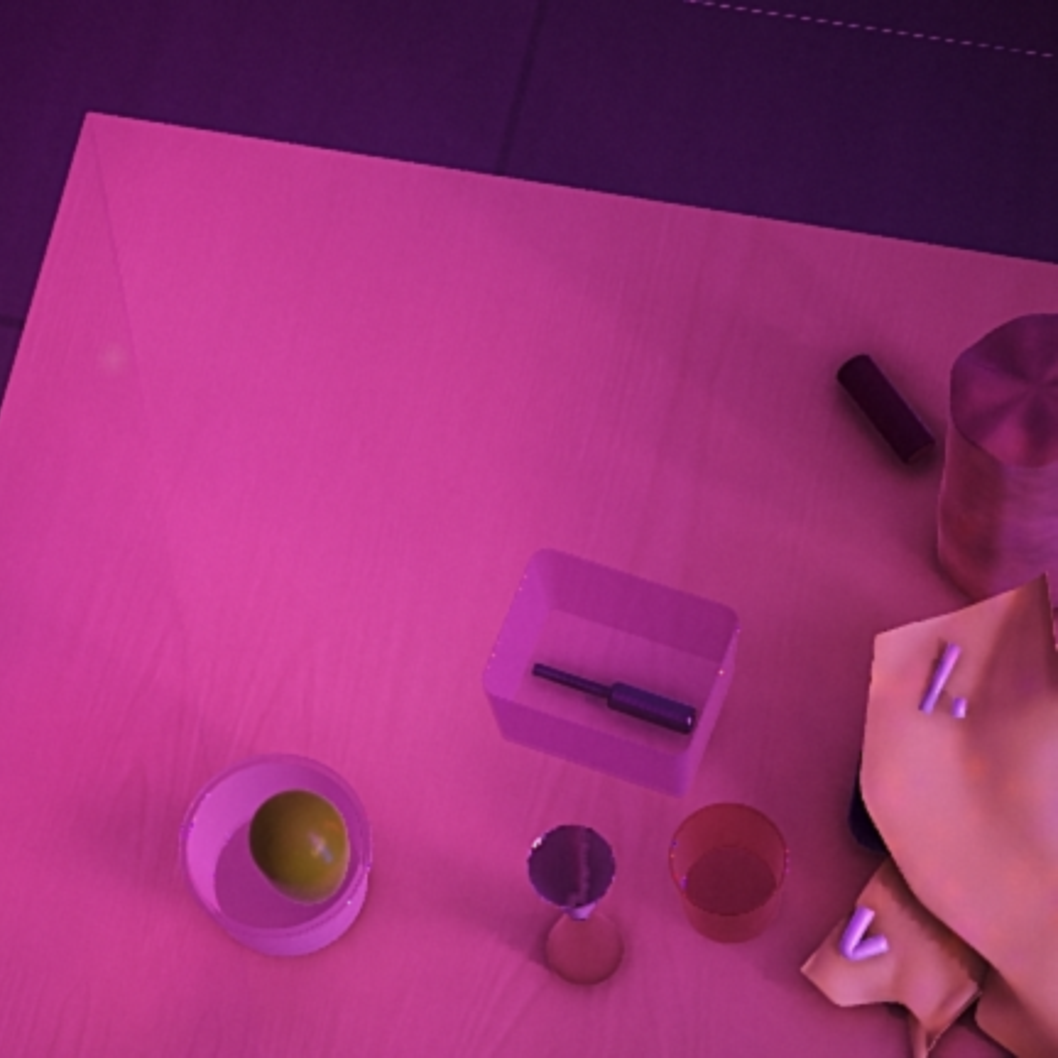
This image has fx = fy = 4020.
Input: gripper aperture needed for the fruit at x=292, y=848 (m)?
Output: 0.06 m
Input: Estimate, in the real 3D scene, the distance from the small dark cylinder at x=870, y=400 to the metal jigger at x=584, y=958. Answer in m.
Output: 0.39 m
